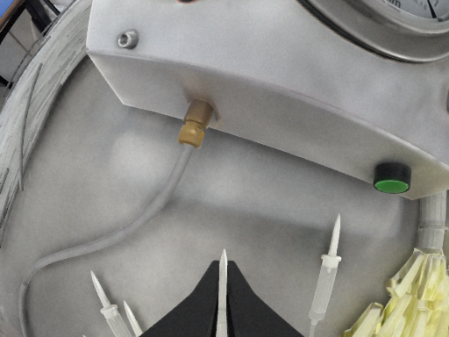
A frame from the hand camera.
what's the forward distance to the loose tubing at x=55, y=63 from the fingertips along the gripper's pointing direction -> 0.104 m.
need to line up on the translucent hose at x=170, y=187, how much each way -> 0.028 m left and 0.033 m up.
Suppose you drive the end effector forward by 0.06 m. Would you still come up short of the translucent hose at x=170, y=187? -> No.
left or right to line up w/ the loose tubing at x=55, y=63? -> Left.
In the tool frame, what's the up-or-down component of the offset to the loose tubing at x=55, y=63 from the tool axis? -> 0.126 m up.
